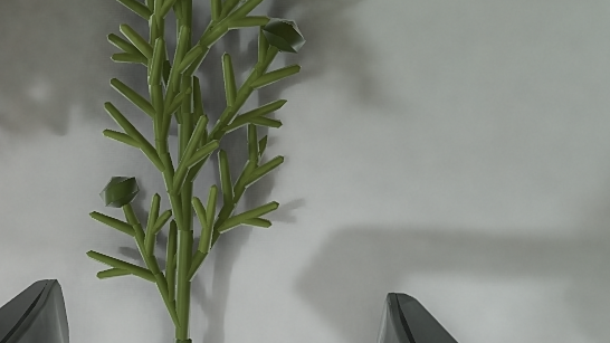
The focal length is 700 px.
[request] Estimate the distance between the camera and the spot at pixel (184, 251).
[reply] Approximately 128 mm.
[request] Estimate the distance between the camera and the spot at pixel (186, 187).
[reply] Approximately 127 mm.
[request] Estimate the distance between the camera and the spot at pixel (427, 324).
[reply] Approximately 92 mm.
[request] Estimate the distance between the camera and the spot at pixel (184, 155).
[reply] Approximately 125 mm.
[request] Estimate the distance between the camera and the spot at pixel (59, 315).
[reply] Approximately 98 mm.
